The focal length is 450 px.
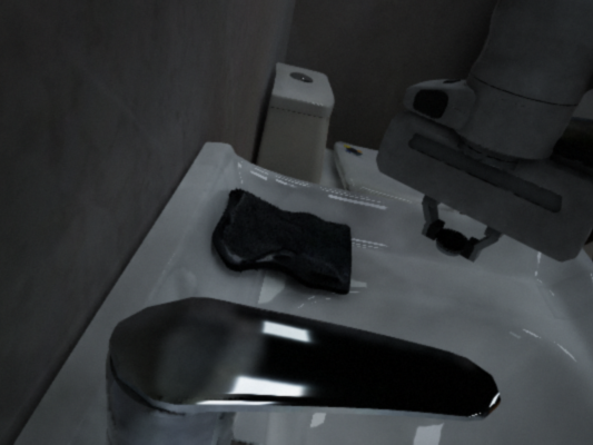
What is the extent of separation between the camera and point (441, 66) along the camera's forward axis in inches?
77.53

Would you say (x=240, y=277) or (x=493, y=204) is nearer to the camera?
(x=493, y=204)

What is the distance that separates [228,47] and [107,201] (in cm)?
37.4

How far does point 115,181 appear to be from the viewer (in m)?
0.291

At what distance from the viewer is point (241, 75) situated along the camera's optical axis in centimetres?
76.2

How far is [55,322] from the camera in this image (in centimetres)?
24.6

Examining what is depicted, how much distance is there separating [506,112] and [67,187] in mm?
310

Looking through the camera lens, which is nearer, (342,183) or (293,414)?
(293,414)

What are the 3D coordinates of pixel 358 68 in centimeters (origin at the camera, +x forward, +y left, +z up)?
(200.1, -27.9, 69.1)

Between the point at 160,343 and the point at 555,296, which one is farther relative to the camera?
the point at 555,296

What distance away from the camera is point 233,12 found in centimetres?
56.8

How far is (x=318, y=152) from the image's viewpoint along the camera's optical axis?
1.257m

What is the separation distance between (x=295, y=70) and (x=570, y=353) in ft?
3.851

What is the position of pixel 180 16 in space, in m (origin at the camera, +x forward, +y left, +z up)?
(0.356, 0.092, 0.165)

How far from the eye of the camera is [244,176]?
532 millimetres

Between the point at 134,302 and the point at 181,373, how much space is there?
19.4 cm

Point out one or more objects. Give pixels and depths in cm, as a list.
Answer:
- dark towel [255,226]: 43.5 cm
- tap [272,359]: 12.9 cm

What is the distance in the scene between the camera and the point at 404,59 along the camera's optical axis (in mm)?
1966
